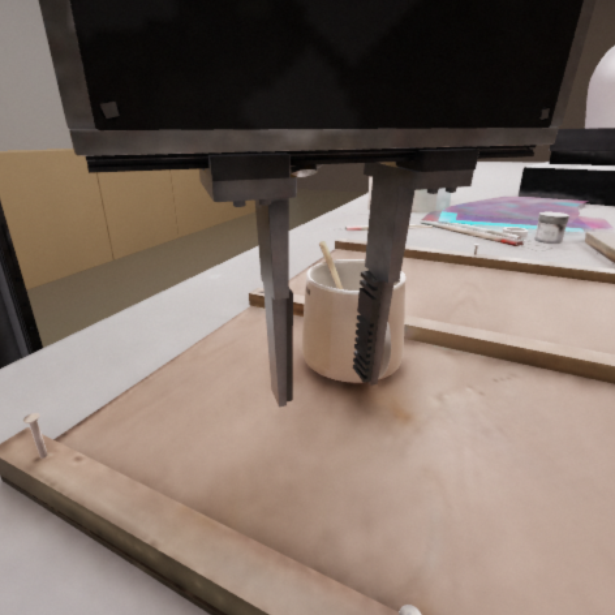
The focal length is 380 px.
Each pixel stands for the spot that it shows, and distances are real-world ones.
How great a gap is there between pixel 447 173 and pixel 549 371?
0.274 meters

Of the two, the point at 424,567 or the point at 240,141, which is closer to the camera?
the point at 240,141

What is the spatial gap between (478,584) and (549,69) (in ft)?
0.694

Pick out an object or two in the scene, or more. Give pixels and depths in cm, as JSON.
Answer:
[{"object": "small black box", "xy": [583, 145], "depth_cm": 123.2}, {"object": "purple sheets", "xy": [473, 211], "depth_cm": 98.0}]

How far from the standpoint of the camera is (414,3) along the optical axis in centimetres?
10.2

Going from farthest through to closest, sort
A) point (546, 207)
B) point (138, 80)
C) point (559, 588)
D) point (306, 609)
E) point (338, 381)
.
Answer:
point (546, 207) > point (338, 381) > point (559, 588) > point (306, 609) > point (138, 80)

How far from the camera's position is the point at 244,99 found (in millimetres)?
97

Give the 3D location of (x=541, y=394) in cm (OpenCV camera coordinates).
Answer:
(18.1, 6.5, 30.7)

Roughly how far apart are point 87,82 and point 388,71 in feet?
0.261

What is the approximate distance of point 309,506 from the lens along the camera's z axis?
0.217 m

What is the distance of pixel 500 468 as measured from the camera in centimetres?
24.1

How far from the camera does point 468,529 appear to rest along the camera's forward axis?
206 millimetres

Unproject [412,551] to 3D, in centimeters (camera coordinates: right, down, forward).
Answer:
(5.0, 11.7, 19.5)

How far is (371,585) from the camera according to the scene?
181mm

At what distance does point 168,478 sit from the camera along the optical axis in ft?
0.762

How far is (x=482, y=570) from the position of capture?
18.8cm

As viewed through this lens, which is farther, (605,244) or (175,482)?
(605,244)

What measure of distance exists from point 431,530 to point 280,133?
0.203 m
